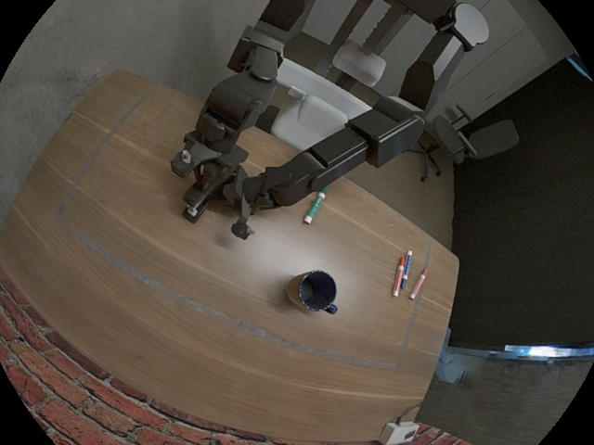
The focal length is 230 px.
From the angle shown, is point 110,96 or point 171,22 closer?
point 110,96

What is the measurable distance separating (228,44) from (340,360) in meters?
1.68

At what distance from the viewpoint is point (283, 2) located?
35.4cm

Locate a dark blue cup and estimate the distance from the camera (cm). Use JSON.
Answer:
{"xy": [302, 290], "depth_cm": 50.5}

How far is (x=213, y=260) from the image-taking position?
0.46m

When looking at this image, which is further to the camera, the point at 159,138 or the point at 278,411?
the point at 159,138

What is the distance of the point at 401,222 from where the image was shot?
673mm

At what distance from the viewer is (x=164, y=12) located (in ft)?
1.55

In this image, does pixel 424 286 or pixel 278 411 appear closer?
pixel 278 411

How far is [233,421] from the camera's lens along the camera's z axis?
1.212 ft

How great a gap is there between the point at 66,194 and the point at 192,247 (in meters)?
0.39

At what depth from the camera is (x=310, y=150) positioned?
0.45 meters

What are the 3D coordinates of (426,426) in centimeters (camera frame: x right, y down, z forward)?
(51.8, 81.9, 53.0)

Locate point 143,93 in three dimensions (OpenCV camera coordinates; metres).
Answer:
(-0.461, -0.388, 0.490)

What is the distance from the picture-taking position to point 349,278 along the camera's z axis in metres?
0.56

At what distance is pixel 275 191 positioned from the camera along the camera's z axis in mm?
413

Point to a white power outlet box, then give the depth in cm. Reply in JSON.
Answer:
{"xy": [391, 433], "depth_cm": 43.2}

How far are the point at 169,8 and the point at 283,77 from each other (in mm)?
560

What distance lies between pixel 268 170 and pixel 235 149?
0.08 m
